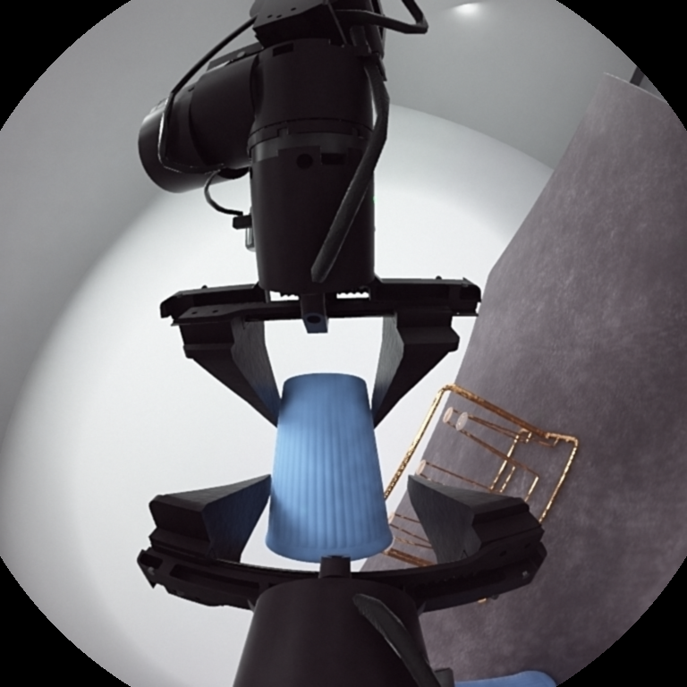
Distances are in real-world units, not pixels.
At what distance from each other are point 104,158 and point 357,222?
186.4 centimetres

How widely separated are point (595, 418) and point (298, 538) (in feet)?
1.022

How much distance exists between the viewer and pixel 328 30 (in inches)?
2.59

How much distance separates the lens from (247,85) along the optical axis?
0.070m

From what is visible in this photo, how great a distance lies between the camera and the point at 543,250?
0.541m

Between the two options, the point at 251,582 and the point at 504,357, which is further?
the point at 504,357

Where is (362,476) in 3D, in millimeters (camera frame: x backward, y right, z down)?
(-136, 10, 70)

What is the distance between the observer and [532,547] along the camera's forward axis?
0.072 meters

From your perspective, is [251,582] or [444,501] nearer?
[251,582]

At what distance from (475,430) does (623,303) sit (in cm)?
40.5

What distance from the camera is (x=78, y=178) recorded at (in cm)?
81.9

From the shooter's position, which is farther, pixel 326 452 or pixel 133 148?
pixel 133 148

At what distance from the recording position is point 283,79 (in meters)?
0.069

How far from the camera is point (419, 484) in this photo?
0.139m

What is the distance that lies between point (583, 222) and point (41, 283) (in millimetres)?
2234

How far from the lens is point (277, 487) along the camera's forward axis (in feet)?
0.450

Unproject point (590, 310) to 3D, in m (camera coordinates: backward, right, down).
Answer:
(-0.286, 0.354, -0.047)
